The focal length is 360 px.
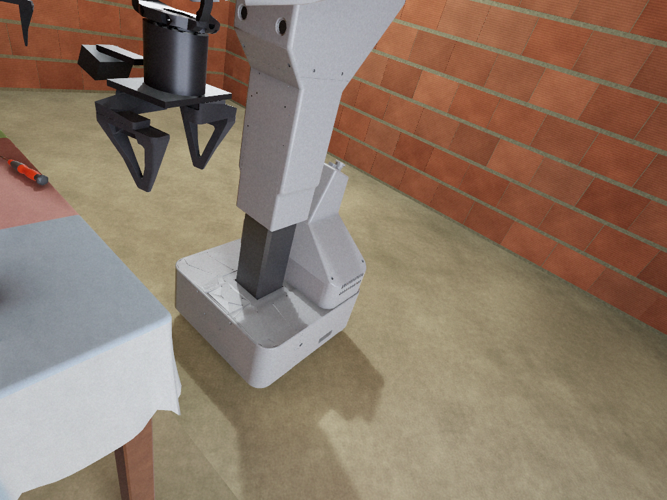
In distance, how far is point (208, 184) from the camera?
2265mm

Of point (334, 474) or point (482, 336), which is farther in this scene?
point (482, 336)

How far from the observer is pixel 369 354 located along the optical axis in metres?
1.447

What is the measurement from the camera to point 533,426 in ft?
4.463

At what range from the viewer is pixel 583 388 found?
63.18 inches

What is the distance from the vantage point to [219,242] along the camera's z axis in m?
1.801

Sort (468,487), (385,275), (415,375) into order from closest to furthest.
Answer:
(468,487) < (415,375) < (385,275)

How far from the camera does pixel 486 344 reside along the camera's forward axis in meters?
1.681

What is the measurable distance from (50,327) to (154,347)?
0.103 metres

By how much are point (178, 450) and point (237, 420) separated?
17.5 centimetres

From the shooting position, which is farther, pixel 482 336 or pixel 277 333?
pixel 482 336

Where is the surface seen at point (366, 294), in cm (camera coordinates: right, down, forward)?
(16.1, 21.8, 175.9)

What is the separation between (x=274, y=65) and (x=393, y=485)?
3.844 ft

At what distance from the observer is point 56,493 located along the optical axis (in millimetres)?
846

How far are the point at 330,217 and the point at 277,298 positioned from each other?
0.342m

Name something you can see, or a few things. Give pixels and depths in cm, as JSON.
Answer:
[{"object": "orange screwdriver", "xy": [25, 169], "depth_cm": 56.7}]

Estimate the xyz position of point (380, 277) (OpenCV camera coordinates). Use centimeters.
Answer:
(24.7, 14.7, 190.7)

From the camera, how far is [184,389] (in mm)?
1131
